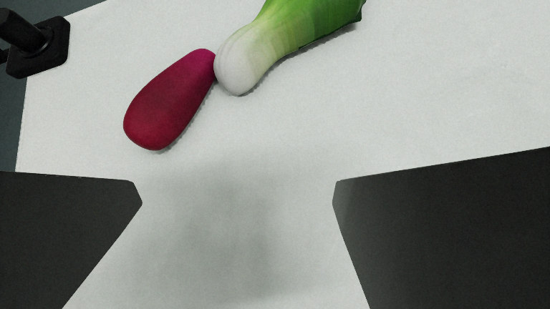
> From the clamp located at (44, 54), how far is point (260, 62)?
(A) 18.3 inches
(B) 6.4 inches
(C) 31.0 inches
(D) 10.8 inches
(D)
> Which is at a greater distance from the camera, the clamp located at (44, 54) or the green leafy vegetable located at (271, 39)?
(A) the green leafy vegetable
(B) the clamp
(B)
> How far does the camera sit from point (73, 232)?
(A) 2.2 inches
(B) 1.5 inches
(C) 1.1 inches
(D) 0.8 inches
(A)
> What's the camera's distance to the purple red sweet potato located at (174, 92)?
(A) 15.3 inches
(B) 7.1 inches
(B)
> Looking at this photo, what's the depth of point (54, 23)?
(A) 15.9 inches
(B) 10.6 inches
(B)
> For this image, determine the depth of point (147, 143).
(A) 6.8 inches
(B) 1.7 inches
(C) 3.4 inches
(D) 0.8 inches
(A)
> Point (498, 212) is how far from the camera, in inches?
0.9 inches
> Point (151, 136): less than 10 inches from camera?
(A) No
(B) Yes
(B)
